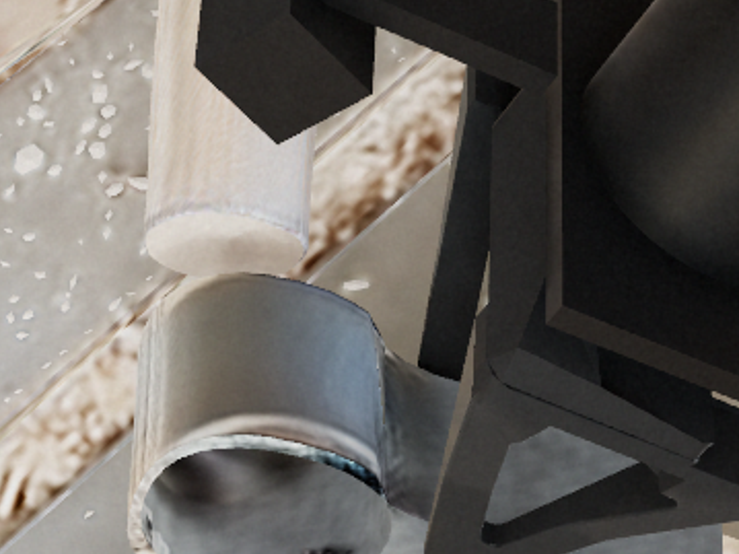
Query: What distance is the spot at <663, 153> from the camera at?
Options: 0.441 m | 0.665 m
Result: 0.665 m
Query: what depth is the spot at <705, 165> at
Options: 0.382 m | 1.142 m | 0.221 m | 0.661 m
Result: 0.661 m
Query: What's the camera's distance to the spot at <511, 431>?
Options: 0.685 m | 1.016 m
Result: 0.685 m
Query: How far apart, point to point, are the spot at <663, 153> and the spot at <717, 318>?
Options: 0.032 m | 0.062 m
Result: 0.032 m
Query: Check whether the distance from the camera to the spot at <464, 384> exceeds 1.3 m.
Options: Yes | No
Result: No
